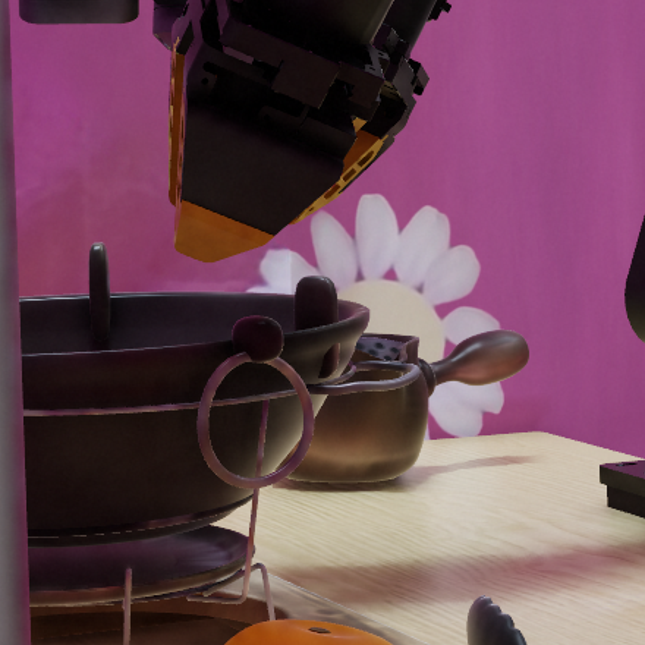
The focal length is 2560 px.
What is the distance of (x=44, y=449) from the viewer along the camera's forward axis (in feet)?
3.099

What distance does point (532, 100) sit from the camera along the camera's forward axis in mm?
1757

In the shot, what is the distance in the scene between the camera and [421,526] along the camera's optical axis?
4.634 ft

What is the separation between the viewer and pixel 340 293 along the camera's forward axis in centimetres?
170.7

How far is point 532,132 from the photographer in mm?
1758

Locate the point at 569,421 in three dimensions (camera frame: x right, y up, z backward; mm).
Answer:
(172, -69, -1779)

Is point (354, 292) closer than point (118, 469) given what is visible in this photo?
No

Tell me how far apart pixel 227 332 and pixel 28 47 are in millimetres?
538

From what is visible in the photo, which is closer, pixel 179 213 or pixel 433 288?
pixel 179 213

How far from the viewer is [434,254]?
1730 mm

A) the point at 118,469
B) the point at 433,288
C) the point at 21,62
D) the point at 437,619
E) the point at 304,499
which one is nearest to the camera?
the point at 118,469

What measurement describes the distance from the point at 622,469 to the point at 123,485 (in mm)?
544

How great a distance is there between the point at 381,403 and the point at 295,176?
0.645m

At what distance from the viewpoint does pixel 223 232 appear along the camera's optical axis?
0.903 meters

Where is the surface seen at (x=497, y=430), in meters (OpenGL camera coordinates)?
(0.121, -0.074, -1.766)

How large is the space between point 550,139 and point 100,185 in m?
0.324

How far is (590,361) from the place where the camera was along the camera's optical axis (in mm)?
1781
